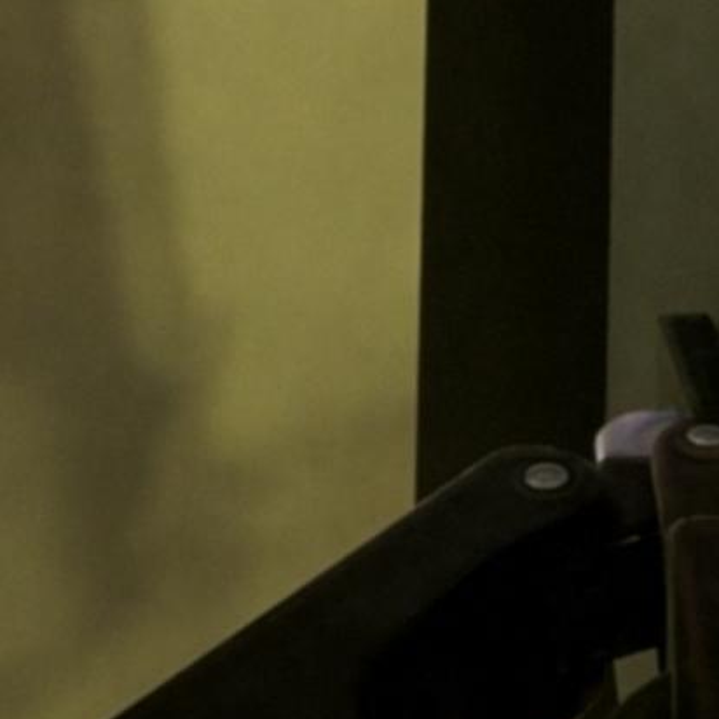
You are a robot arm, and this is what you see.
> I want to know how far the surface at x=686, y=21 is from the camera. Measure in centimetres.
18.4 cm
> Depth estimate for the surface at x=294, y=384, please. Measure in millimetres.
1376 mm
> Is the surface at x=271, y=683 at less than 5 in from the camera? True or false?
true
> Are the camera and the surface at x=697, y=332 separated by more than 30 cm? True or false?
false
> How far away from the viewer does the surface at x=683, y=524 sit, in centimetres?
9.7 cm
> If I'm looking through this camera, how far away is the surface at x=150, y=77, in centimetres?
118.8 cm
